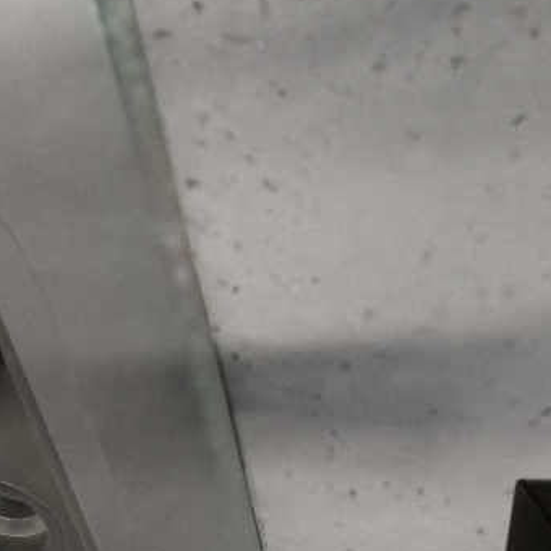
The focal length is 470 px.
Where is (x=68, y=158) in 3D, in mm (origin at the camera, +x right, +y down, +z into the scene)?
(-39, -22, 84)

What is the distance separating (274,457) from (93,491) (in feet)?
0.18

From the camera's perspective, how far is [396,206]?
9.5 cm

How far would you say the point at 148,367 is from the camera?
0.11 m

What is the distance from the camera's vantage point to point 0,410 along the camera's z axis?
0.29 m

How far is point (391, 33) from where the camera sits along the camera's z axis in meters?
0.08

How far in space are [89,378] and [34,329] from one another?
19 mm

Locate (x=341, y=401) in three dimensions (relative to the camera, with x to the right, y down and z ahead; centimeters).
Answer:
(1.5, 2.9, 11.9)

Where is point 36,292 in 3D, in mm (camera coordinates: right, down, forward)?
(-55, 3, 108)

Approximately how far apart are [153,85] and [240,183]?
25mm

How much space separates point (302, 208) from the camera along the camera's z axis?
9.5cm

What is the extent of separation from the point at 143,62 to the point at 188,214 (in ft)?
0.10

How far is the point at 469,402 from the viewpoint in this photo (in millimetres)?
119

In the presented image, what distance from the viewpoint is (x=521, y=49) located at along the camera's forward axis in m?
0.08

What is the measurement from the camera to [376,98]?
0.08 meters

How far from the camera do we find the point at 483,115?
0.09 metres
